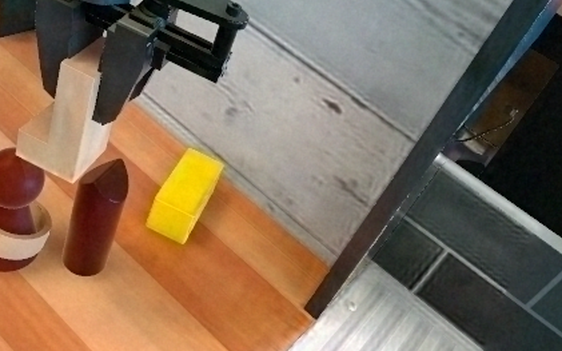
1. Compared with point <90, 138>, is the yellow block @ <180, 218> closer to the camera? (Y/N)
N
2. Which is farther out, point <3, 71> or point <72, 320>?
Point <3, 71>
3. Give me the depth of the light tan ring @ <20, 250>. Use cm.
31.8 cm
